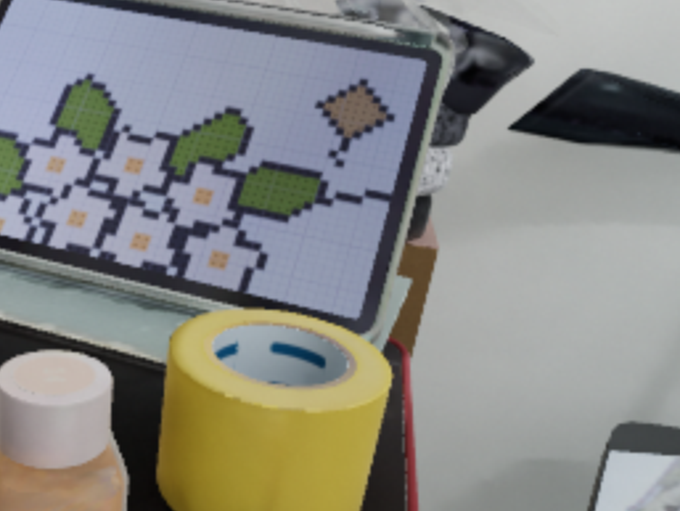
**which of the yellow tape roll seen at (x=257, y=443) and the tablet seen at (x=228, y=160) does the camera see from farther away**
the tablet

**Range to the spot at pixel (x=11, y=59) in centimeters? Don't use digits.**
forty centimetres

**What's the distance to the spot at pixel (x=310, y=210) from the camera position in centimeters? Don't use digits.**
thirty-six centimetres

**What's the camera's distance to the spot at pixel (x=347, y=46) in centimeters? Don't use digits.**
forty centimetres

